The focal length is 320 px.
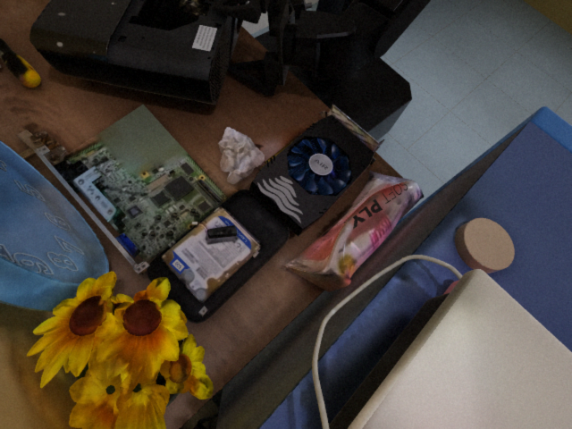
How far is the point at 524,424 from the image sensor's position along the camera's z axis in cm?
15.3

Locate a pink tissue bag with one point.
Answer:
(338, 249)

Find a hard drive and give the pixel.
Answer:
[194, 264]

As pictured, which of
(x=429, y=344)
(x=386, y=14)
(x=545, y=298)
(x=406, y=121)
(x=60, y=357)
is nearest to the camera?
(x=429, y=344)

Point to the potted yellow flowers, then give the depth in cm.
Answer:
(117, 357), 22.9 cm

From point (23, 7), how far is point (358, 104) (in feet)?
3.341

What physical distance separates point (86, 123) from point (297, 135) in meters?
0.314

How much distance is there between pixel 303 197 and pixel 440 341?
27.0 centimetres

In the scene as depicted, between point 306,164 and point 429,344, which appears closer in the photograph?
point 429,344

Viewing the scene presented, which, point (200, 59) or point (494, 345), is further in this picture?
point (200, 59)

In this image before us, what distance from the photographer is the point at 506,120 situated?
1.721 meters

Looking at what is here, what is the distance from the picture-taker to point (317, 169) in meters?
0.431

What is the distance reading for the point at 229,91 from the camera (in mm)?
538

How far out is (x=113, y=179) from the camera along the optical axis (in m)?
0.437

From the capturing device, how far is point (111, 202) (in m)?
0.407

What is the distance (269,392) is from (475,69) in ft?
7.133

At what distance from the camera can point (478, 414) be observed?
0.152 metres

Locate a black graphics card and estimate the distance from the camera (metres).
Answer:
(301, 201), 0.409 metres

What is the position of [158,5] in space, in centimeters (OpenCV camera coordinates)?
(-20.2, -33.1, 51.1)

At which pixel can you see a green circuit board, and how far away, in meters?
(135, 191), 0.435 meters

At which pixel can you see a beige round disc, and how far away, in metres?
(479, 233), 0.260 metres

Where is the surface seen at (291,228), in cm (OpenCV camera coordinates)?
(0.7, 1.8, 41.1)

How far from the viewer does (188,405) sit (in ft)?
1.155
